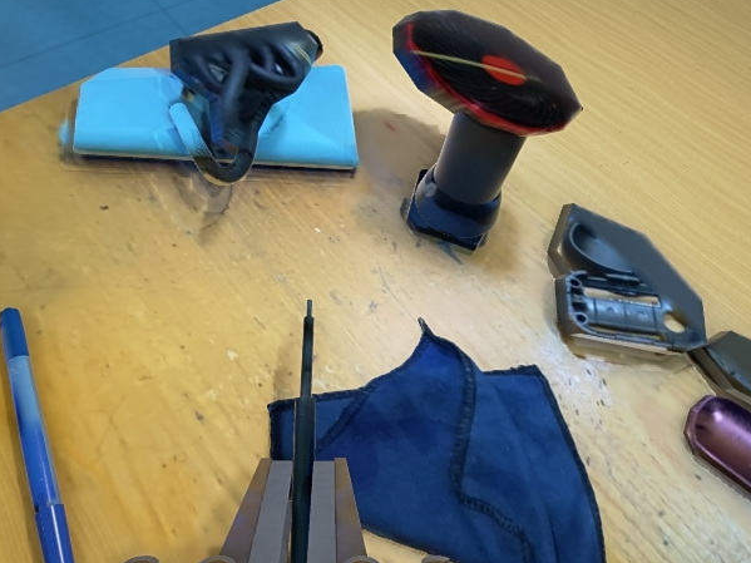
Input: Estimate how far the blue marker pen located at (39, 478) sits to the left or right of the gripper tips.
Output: Just about 10.8 centimetres to the left.
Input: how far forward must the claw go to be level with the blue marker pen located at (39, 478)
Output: Approx. 2.3 centimetres.
